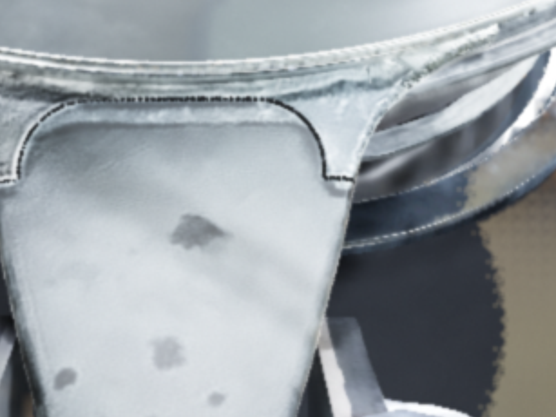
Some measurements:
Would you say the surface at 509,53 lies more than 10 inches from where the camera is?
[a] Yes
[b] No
[b] No
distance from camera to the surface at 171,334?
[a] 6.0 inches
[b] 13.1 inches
[a] 6.0 inches
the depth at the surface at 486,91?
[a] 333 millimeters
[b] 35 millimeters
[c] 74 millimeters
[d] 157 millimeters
[a] 333 millimeters
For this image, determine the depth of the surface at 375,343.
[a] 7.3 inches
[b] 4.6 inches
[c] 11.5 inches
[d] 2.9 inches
[c] 11.5 inches
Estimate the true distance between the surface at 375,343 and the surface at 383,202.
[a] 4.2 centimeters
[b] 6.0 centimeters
[a] 4.2 centimeters
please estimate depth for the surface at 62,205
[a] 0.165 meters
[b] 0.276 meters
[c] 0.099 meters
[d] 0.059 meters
[a] 0.165 meters
